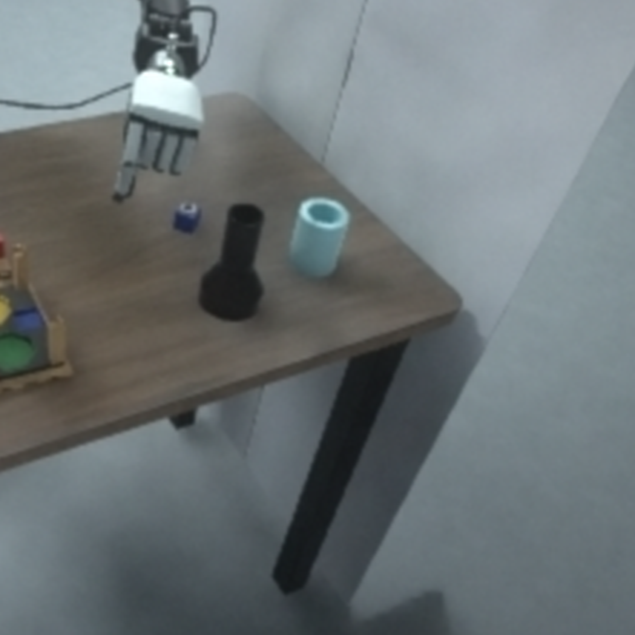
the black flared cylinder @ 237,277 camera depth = 1.018 metres
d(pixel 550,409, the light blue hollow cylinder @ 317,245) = 1.250 metres
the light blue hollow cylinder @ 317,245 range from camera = 1.108 metres
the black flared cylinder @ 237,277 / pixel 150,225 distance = 0.203 metres
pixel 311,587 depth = 1.643 metres
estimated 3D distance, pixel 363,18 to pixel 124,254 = 0.457 metres
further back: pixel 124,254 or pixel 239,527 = pixel 239,527
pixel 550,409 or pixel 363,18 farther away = pixel 550,409
